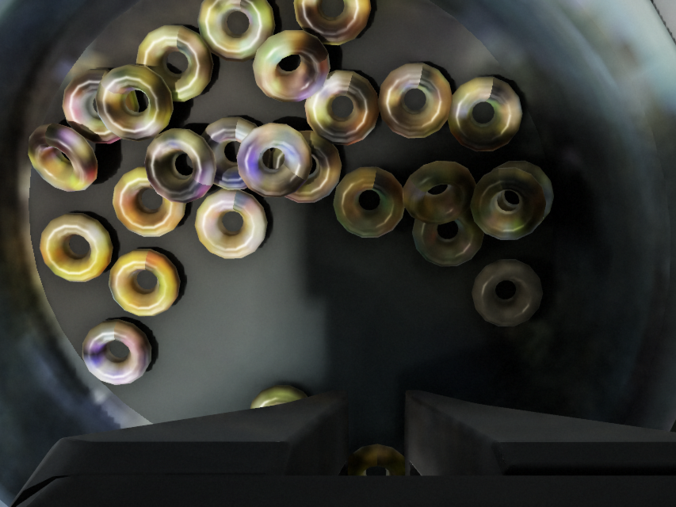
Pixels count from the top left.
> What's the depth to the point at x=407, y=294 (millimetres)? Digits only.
141
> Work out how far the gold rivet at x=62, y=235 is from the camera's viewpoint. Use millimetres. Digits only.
136
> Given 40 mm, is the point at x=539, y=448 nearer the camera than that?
No
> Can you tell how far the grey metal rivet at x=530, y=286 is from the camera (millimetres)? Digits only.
136
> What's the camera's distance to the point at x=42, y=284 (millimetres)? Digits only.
142
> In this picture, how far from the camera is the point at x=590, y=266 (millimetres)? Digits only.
133
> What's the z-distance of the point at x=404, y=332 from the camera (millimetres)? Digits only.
143
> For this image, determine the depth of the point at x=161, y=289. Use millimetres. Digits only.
138
